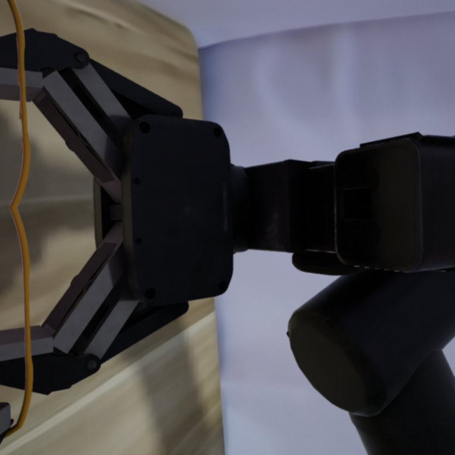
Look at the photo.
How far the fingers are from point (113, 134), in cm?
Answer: 7.4 cm from the fingertips.
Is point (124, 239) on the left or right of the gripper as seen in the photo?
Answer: Right, no doubt.
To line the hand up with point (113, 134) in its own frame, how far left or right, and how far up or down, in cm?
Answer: You'd move 1.0 cm to the right and 3.3 cm up.
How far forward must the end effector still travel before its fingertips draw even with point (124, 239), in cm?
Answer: Roughly 5.1 cm ahead of the tips.
